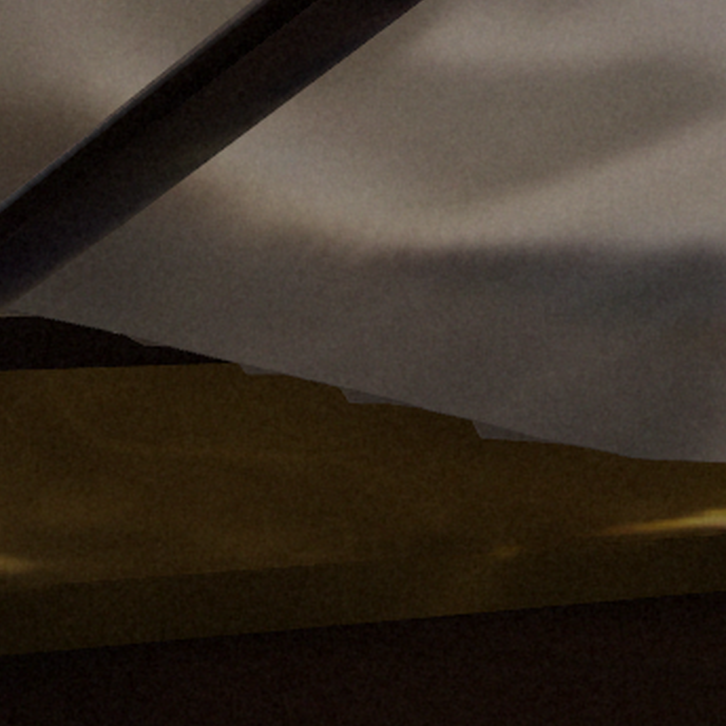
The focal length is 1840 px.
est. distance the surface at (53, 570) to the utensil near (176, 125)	212 millimeters.
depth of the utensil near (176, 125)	71 millimeters.
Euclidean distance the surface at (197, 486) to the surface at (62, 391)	43 millimeters.
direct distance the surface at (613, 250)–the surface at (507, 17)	32 millimeters.
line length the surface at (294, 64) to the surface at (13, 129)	171 millimeters.
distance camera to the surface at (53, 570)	276 millimeters.
